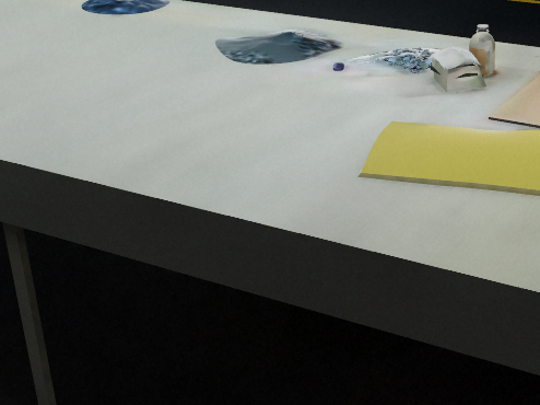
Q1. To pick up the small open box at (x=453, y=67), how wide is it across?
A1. 0.12m

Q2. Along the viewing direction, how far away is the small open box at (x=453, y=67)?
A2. 2.32m

